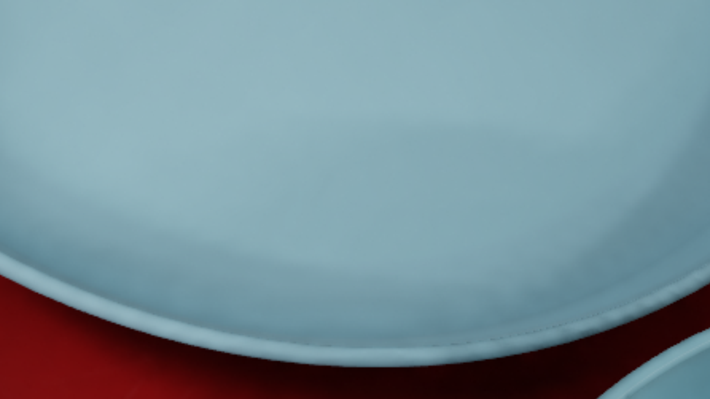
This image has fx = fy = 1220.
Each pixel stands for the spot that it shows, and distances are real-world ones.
The distance separating point (x=446, y=162) and point (x=438, y=116) is roughly 0.3 in.
The actual distance between point (x=600, y=345) and point (x=174, y=259) is close to 2.4 in.
Measured from the camera, point (x=600, y=345) is 6.8 in away.
From where the picture was taken, point (x=446, y=162) is about 6.9 in away.
